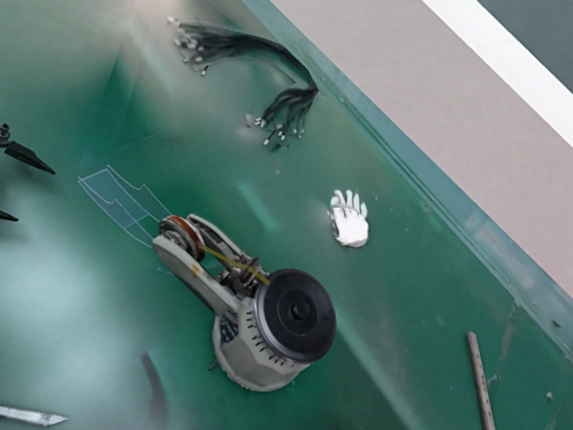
What's the camera's distance to the clear plastic cover at pixel <115, 193>? Give it in m. Digits only. 0.471
how far away is the craft knife at pixel <32, 419> from the camera in this shot
Give it in m. Digits only. 0.295
distance camera the metal bar at pixel <476, 361>
Give it in m. Digits only. 0.613
how much further back is pixel <158, 60> compared to the machine at pixel <277, 340>
Give it in m. Digits only. 0.395
Estimate the camera's range to the narrow wheel at pixel <167, 226>. Give it in m. Digits only. 0.381
depth of the white glove at pixel <347, 235>
Give it in m. Digits only. 0.639
How do pixel <478, 385> and pixel <412, 423> compare, which is closer to the camera? pixel <412, 423>
Estimate, in the real 3D scene, the distance from the machine at pixel <277, 340> to the craft knife at pixel <32, 419>. Give it in m. Digits only. 0.279
